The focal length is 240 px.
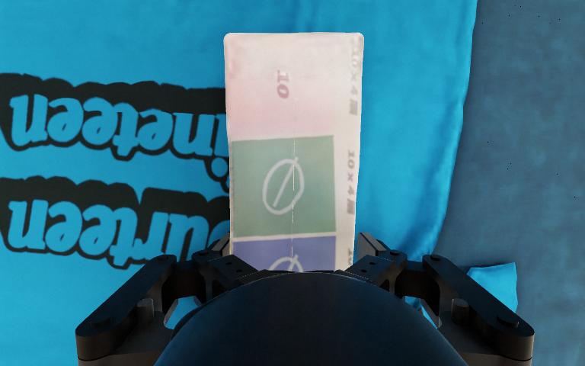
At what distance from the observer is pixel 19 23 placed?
16.9 cm

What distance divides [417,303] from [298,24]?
22.3 cm

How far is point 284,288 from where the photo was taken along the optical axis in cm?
4.6

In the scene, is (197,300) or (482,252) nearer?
(197,300)

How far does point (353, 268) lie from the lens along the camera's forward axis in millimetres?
99

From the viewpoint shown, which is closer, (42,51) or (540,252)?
(42,51)

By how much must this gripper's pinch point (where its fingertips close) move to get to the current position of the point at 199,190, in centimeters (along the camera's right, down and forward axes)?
(-7.4, -3.9, 0.4)

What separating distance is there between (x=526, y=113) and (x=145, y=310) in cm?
26.5

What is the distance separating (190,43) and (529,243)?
0.985ft

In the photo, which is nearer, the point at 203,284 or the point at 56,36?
the point at 203,284

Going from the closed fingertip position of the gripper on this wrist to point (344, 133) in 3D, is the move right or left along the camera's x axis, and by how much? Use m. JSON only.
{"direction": "right", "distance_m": 0.025}

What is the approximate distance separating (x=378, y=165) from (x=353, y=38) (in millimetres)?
90

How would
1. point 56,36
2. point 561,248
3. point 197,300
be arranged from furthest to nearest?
1. point 561,248
2. point 56,36
3. point 197,300

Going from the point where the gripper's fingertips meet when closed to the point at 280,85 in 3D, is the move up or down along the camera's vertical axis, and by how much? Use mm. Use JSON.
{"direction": "up", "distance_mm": 95}

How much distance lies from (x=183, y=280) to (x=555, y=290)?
0.282 m

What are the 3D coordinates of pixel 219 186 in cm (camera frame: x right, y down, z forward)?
(-5.5, 0.3, 18.2)

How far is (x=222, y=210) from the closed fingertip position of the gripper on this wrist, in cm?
6.2

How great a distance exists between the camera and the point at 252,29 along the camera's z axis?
0.170 m

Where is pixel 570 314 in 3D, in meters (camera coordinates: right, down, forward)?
(0.228, 0.108, 0.199)

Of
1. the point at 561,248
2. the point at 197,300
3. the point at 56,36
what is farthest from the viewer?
the point at 561,248

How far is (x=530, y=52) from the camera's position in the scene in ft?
0.581

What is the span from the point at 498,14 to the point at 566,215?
0.162 m

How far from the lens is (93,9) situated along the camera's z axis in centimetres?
16.9

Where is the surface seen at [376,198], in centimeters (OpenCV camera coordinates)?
(6.4, 1.2, 18.4)

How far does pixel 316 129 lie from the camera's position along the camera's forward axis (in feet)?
0.427

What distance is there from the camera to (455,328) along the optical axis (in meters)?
0.082

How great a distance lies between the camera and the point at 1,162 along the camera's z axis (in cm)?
17.9
